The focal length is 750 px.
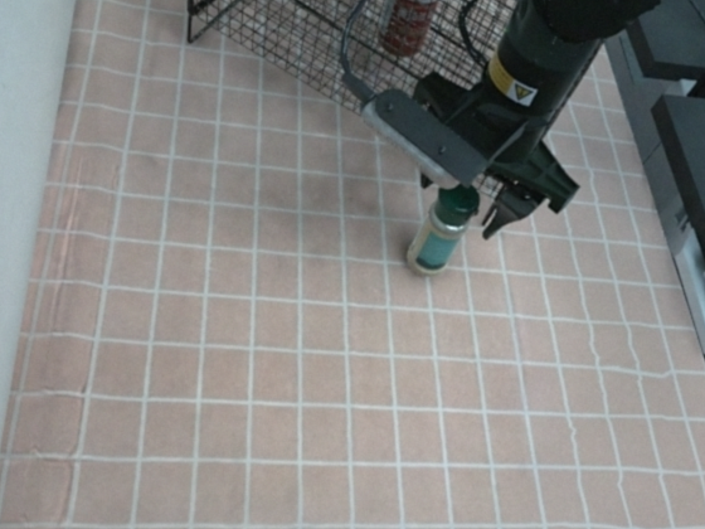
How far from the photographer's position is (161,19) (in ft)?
2.61

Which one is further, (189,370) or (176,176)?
(176,176)

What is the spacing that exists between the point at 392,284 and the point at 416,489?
0.19 m

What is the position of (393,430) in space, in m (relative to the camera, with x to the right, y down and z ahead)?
(0.034, 0.134, 0.604)

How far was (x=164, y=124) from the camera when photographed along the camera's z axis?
0.72 m

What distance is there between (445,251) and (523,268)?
0.11 m

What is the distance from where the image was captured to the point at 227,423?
580mm

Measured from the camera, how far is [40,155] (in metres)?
0.64

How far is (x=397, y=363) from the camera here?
63.6 centimetres

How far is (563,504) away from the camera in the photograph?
1.959ft

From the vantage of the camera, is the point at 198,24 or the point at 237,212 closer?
the point at 237,212

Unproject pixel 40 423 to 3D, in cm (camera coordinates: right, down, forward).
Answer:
(-22.1, 11.4, 54.4)

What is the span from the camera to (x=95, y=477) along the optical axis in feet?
1.76

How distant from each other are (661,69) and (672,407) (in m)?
0.43

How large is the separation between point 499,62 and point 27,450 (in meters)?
0.41

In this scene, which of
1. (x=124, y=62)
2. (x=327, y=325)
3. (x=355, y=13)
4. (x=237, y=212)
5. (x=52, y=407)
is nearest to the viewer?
(x=355, y=13)

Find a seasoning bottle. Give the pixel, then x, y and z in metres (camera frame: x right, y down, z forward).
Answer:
[426,261], at (0.066, -0.002, 0.671)

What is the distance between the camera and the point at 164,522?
20.94 inches
